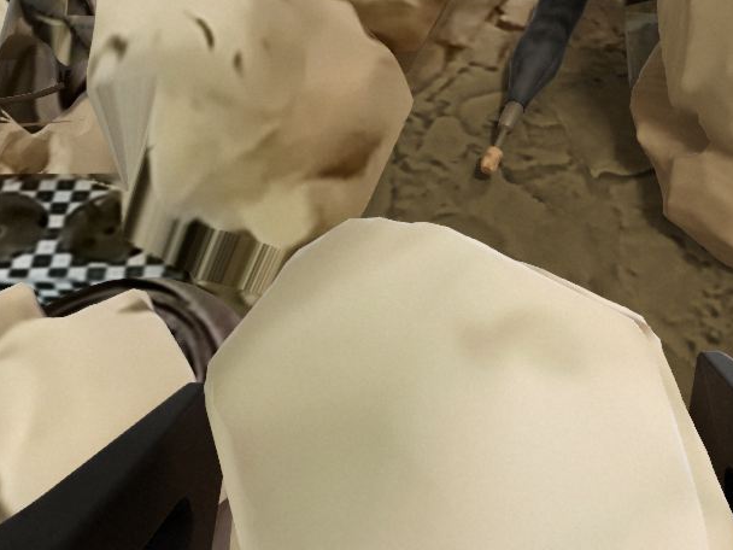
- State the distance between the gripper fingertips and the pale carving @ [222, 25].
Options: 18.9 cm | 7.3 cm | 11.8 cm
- 18.9 cm
